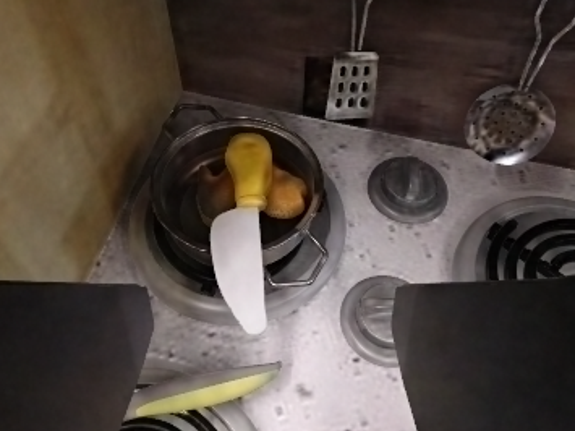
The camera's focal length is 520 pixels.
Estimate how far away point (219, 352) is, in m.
0.284
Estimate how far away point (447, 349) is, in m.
0.074
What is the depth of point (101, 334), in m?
0.082
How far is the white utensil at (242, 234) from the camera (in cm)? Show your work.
Physical size ~ 2.6 cm
Endpoints: (210, 233), (260, 235)
Size in pixels = sqrt((260 - 210)**2 + (235 - 233)**2) = 50 px
Distance = focal length * physical size / size in pixels = 520 * 2.6 / 50 = 27.0 cm
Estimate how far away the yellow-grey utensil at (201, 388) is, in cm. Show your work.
Physical size ~ 1.6 cm
Endpoints: (198, 372), (205, 406)
Size in pixels = sqrt((205 - 198)**2 + (406 - 372)**2) = 35 px
Distance = focal length * physical size / size in pixels = 520 * 1.6 / 35 = 23.8 cm
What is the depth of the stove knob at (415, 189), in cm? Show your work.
Physical size ~ 3.6 cm
Endpoints: (390, 165), (429, 203)
Size in pixels = sqrt((429 - 390)**2 + (203 - 165)**2) = 54 px
Distance = focal length * physical size / size in pixels = 520 * 3.6 / 54 = 34.7 cm
